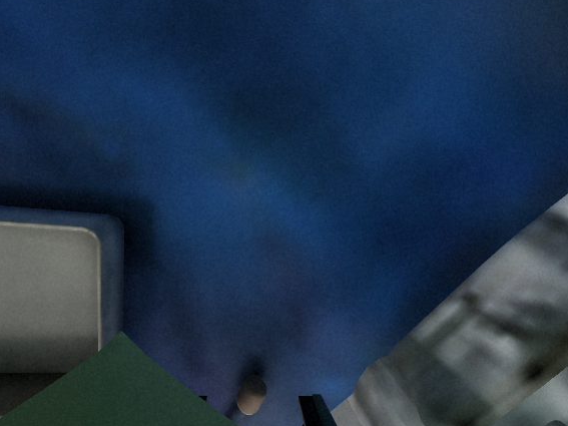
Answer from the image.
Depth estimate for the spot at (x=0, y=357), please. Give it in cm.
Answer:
10.0 cm
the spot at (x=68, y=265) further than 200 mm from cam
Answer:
nope
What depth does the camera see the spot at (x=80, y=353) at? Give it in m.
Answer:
0.110 m
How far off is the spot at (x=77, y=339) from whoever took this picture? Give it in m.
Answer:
0.108 m
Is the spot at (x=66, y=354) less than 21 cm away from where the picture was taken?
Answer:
yep
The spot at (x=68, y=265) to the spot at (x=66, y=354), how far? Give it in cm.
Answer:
5.0 cm
